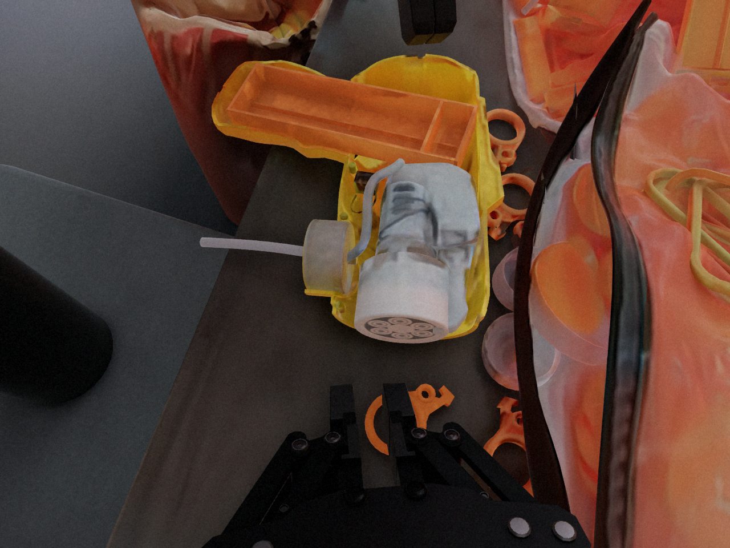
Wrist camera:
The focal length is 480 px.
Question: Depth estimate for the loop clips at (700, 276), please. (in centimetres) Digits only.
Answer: 13.3

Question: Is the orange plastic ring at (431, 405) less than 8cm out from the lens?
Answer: No.

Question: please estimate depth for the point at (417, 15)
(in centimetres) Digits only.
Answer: 17.0

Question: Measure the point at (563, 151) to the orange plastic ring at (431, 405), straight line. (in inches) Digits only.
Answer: 4.6

